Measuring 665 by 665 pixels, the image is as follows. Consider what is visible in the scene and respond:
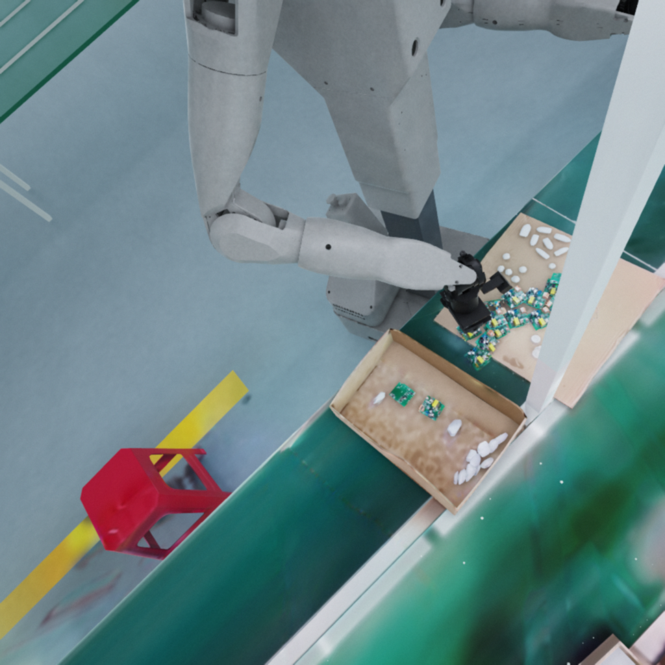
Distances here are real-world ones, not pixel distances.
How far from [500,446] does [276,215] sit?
0.693 metres

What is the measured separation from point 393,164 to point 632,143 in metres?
0.790

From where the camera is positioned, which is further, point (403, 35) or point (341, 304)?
point (341, 304)

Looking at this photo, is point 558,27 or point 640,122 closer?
point 640,122

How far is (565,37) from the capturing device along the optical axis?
965mm

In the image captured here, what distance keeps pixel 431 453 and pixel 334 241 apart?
55.0cm

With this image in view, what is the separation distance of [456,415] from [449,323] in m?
0.234

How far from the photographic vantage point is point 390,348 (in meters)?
1.213

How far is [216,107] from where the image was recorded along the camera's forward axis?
68.5cm

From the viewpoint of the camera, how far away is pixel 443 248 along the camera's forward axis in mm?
1835

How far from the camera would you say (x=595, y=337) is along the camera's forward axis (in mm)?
1074

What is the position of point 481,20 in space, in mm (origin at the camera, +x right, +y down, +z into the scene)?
(319, -667, 1007)

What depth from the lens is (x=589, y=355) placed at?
106.3cm

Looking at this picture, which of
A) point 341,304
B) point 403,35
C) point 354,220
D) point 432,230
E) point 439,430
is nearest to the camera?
point 403,35

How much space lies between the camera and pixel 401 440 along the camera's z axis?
1118 mm

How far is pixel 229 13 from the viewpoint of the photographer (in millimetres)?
637

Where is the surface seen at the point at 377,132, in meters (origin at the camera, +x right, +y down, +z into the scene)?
(0.096, -0.424, 1.000)
